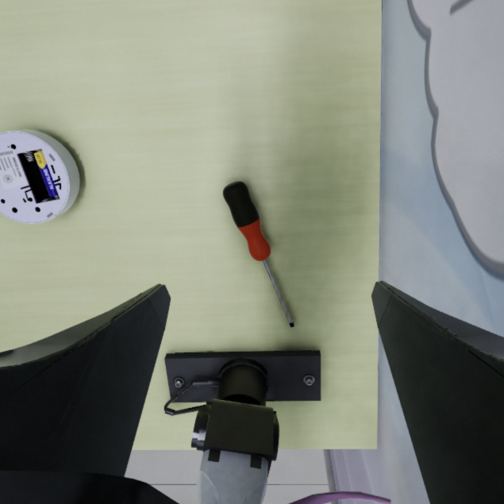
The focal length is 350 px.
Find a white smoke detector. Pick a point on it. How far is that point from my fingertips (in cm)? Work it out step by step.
Where the fingertips would meet: at (267, 280), depth ≈ 14.5 cm
White smoke detector: at (3, 161), depth ≈ 38.2 cm
Ahead = object depth − fingertip depth = 38.2 − 14.5 = 23.7 cm
Right of the fingertips ≈ -27.9 cm
Down from the fingertips ≈ -8.4 cm
Straight-line distance = √(ahead² + right² + down²) = √(23.7² + (-27.9)² + (-8.4)²) = 37.6 cm
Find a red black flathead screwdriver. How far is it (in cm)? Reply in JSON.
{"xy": [243, 218], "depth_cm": 39.6}
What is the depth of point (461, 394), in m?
0.083
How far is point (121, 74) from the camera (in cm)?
38.5
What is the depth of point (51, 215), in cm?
39.8
